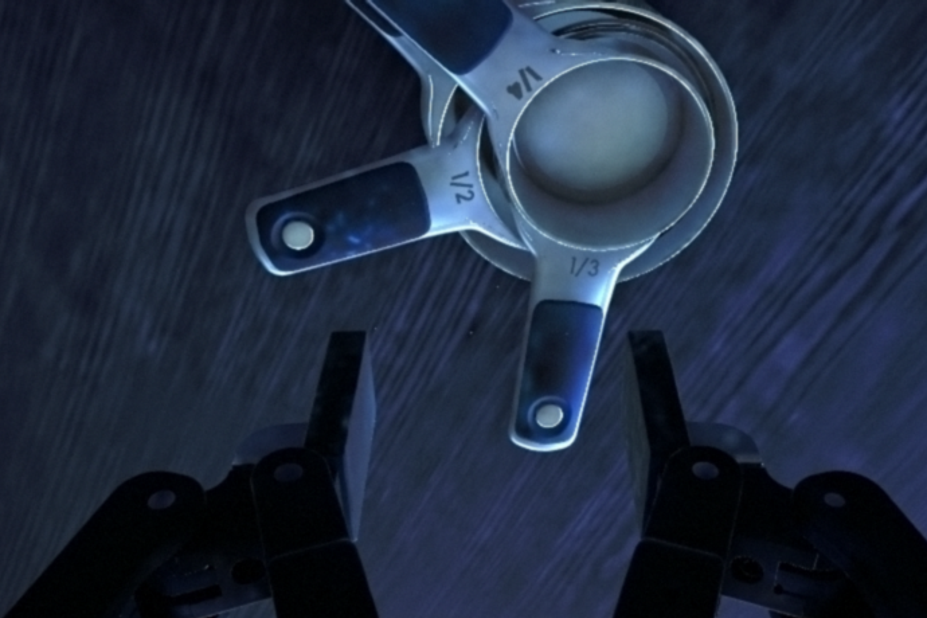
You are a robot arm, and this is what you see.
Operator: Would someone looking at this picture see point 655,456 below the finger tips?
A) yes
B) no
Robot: A) yes
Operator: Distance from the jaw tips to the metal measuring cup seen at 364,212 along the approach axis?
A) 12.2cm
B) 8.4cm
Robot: B) 8.4cm
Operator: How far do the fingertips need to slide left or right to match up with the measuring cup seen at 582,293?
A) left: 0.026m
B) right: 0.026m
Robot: B) right: 0.026m
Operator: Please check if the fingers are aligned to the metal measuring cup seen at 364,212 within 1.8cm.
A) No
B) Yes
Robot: A) No
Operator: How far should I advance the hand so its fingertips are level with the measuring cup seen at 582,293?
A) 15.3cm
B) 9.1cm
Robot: B) 9.1cm
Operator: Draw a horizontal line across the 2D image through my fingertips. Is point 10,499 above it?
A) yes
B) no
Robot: B) no
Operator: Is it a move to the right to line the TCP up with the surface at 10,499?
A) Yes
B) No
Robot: B) No
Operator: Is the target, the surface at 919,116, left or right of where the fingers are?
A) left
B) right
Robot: B) right
